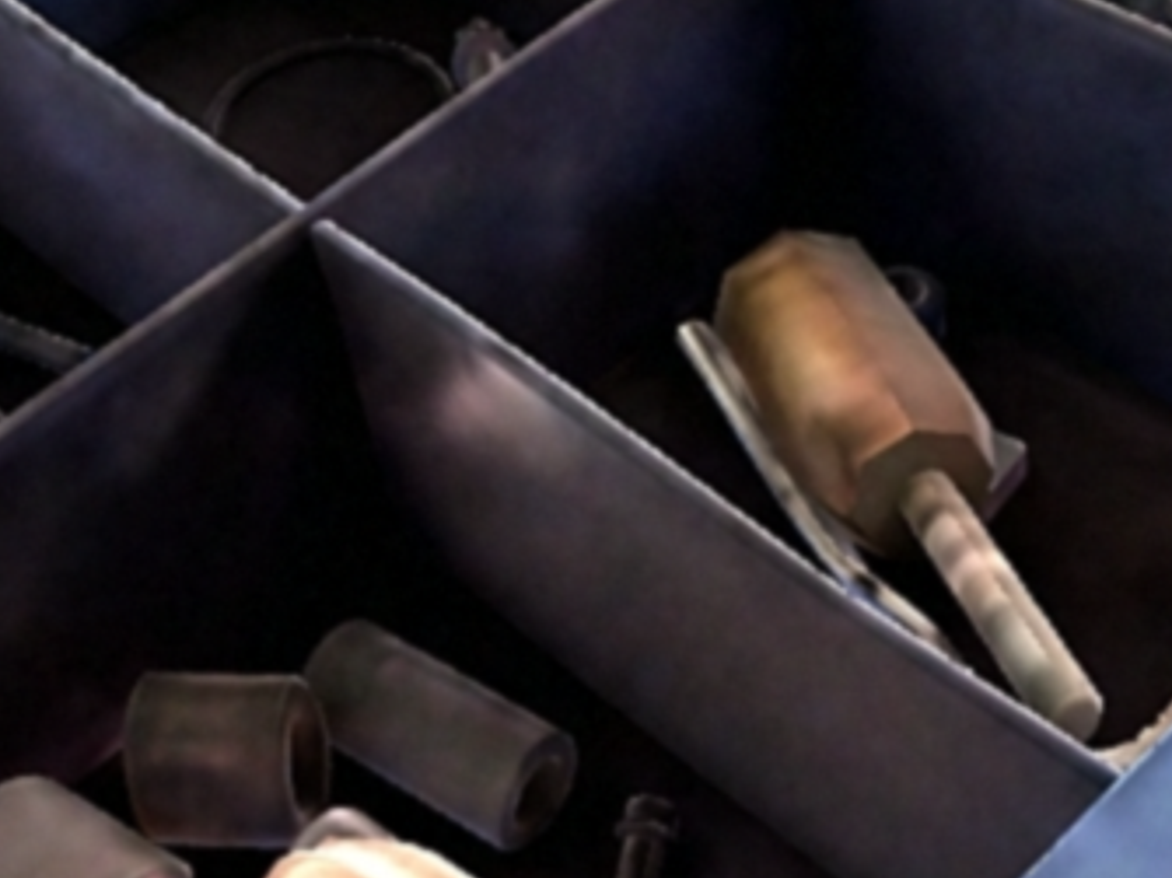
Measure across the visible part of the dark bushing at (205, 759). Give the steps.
Real size ≈ 3.0 cm
Endpoints: (123, 759), (327, 759)
Size in pixels = 327 − 123 = 204 px
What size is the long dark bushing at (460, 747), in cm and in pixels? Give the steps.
Real size ≈ 4.2 cm
Endpoints: (310, 657), (559, 807)
Size in pixels = √((559 − 310)² + (807 − 657)²) = 291 px
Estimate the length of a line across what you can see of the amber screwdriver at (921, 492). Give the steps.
Real size ≈ 2.5 cm
Endpoints: (857, 541), (991, 441)
Size in pixels = √((991 − 857)² + (541 − 441)²) = 167 px
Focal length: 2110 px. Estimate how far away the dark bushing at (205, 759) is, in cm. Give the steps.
Distance = focal length × real size / size in pixels = 2110 × 3.0 / 204 = 31.0 cm
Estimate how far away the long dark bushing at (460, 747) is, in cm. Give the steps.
Distance = focal length × real size / size in pixels = 2110 × 4.2 / 291 = 30.5 cm
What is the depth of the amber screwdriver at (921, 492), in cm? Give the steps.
Distance = focal length × real size / size in pixels = 2110 × 2.5 / 167 = 31.6 cm
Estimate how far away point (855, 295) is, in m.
0.325
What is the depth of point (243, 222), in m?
0.307
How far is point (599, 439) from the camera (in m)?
0.261
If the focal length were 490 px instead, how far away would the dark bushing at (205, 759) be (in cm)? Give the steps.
Distance = focal length × real size / size in pixels = 490 × 3.0 / 204 = 7.2 cm
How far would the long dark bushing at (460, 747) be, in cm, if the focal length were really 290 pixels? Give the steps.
Distance = focal length × real size / size in pixels = 290 × 4.2 / 291 = 4.2 cm
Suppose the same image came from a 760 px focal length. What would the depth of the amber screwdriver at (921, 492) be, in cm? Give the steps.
Distance = focal length × real size / size in pixels = 760 × 2.5 / 167 = 11.4 cm
